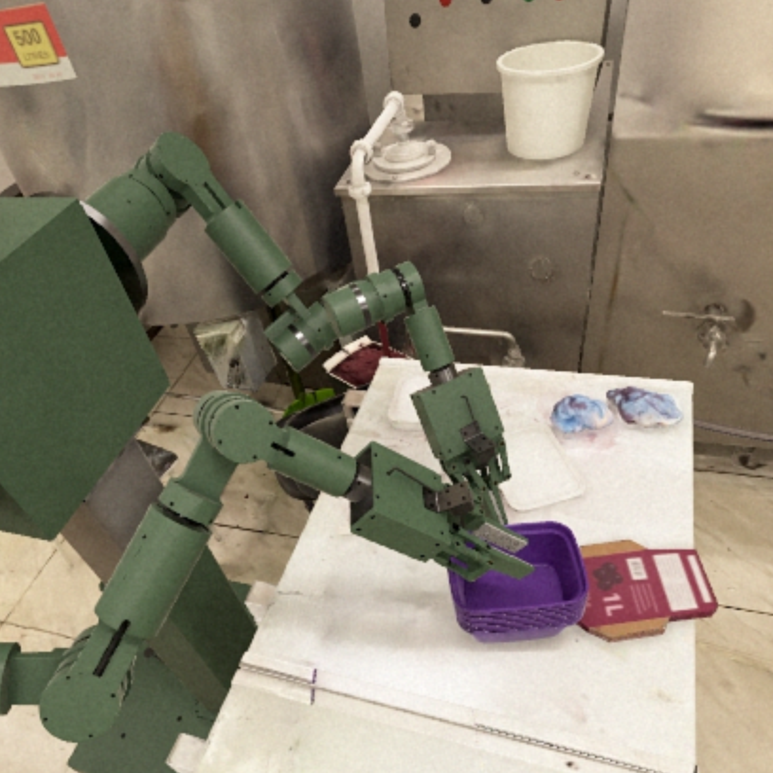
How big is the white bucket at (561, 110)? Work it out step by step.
Physical size ≈ 27.4 cm
Edges: (550, 42), (550, 159)
Apparent size = 159 - 42 = 117 px
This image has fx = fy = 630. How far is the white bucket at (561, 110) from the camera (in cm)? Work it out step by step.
Distance = focal length * physical size / apparent size = 630 * 27.4 / 117 = 147.5 cm
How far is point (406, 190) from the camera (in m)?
1.57
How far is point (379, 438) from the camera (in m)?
1.17
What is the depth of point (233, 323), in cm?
185.6
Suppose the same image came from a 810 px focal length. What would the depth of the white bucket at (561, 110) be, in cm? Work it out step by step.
Distance = focal length * physical size / apparent size = 810 * 27.4 / 117 = 189.7 cm
